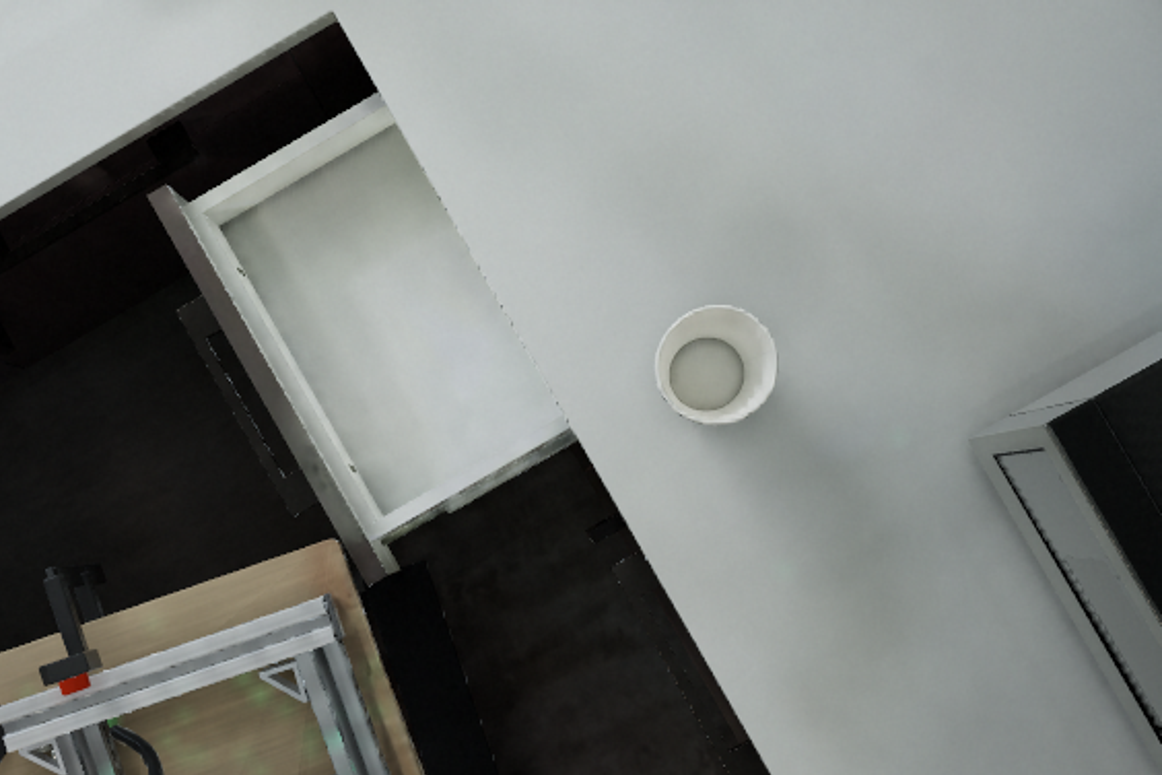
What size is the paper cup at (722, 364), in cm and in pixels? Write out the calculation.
Physical span ≈ 9.0 cm
Edge pixels: (655, 364), (778, 364)
Span in the image = 778 - 655 = 123 px
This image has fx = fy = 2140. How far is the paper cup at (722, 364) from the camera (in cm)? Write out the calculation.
Distance = focal length * physical span / span in the image = 2140 * 9.0 / 123 = 156.6 cm
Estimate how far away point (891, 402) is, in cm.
168.1
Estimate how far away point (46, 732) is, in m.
1.722
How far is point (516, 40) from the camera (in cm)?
170.9
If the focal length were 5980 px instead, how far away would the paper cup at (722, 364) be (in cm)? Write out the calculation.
Distance = focal length * physical span / span in the image = 5980 * 9.0 / 123 = 437.6 cm
